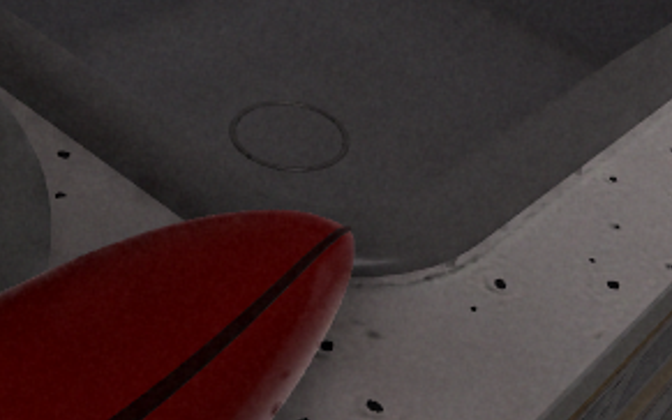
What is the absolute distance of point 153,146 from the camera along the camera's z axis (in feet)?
0.504

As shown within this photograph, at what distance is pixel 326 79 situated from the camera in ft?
1.012

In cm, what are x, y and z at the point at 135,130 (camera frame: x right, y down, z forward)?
(-3.1, -1.2, 15.6)

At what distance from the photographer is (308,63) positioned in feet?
1.031

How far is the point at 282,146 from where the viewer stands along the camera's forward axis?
0.911 feet

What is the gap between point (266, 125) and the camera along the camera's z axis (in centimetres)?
28.5

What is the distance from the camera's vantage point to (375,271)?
14.1cm

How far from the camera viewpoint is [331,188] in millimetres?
266

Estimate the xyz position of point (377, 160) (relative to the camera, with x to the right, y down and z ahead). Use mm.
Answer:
(12, -14, 279)

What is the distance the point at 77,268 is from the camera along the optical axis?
96 mm

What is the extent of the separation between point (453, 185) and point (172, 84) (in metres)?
0.157

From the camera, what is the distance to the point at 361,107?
0.981 ft

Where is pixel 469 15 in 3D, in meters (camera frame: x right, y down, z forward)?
(0.047, -0.069, 0.354)
